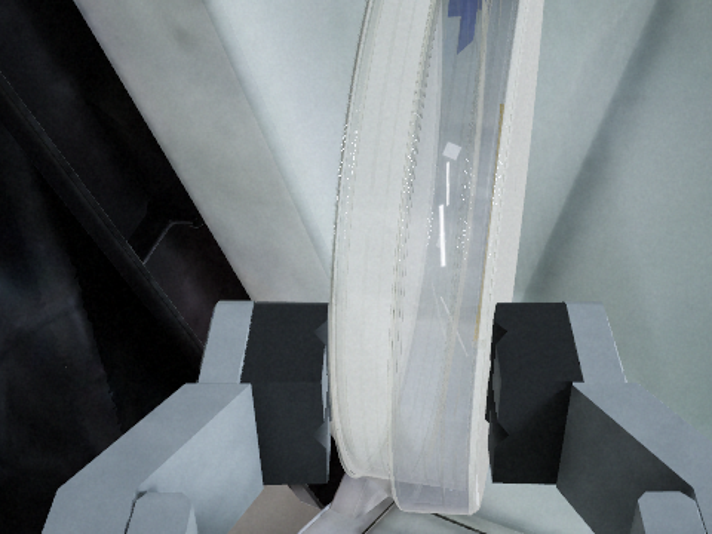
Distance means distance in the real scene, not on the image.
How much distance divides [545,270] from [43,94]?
211 mm

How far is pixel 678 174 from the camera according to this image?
1.193 feet

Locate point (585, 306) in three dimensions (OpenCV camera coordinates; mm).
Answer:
(29, 5, 120)

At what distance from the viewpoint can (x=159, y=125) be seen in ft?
0.618

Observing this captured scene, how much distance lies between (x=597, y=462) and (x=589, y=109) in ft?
0.876

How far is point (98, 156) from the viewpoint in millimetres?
206

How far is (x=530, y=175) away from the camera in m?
0.312

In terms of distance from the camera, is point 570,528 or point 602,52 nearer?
point 570,528

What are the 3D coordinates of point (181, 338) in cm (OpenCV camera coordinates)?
(-4.4, 1.8, 24.6)

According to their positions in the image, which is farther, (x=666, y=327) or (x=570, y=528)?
(x=666, y=327)

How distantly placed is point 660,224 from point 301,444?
0.268 meters

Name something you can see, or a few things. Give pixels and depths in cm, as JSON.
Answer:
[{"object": "petri dish", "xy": [450, 177], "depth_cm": 10.8}]

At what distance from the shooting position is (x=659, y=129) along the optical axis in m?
0.377

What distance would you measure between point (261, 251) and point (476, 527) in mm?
154

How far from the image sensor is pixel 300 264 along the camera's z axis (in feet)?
0.697

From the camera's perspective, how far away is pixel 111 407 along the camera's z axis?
270mm

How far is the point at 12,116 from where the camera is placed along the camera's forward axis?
17.7 cm

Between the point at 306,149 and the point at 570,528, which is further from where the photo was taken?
the point at 570,528
